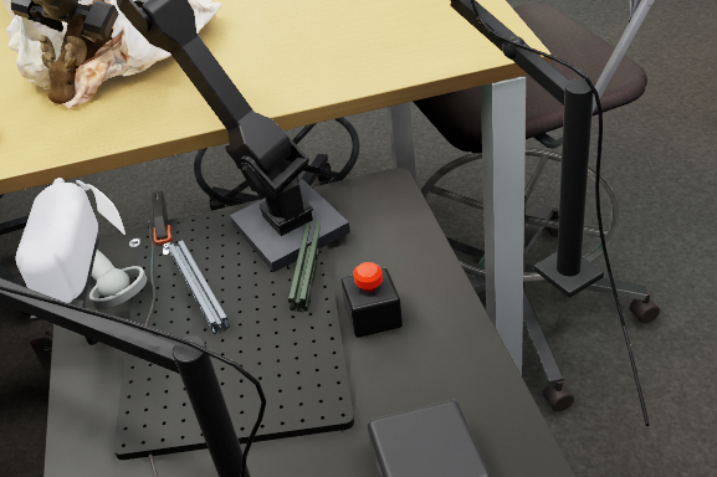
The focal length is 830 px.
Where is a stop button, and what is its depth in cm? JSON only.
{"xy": [368, 317], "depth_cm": 112.0}
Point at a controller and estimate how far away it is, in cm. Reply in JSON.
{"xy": [114, 277], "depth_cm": 127.9}
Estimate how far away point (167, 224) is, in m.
1.38
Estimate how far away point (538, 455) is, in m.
0.96
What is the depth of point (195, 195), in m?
2.87
